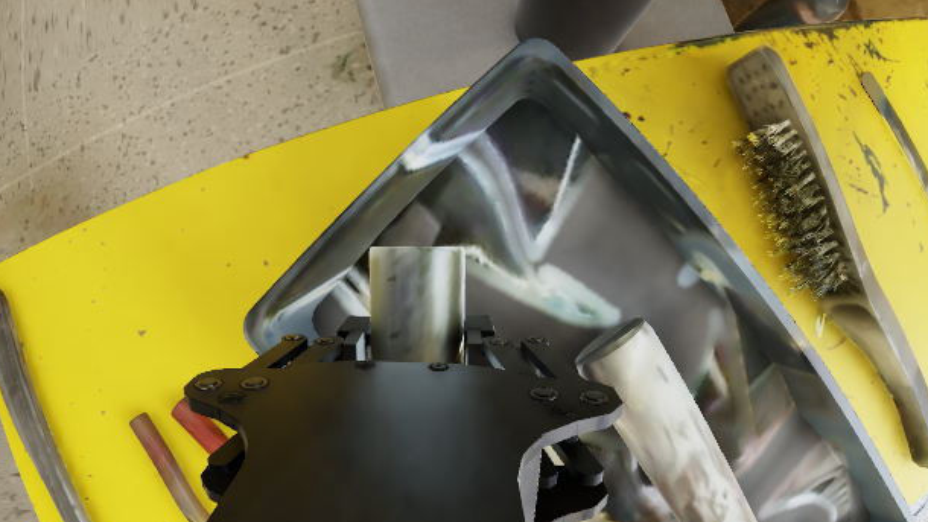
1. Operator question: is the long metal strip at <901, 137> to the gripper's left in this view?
No.
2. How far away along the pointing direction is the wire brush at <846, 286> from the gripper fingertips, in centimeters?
7.6 cm from the fingertips.
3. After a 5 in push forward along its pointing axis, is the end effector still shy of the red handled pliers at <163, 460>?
No.
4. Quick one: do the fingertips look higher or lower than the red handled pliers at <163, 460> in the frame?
The fingertips are higher in the frame.
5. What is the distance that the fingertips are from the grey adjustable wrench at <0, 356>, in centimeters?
About 31.9 cm.
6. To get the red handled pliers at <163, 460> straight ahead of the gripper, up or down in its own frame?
It's down in the gripper's frame.
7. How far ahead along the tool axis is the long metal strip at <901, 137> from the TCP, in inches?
5.1 in or so.
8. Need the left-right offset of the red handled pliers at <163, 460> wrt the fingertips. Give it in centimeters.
It's 16.3 cm left.
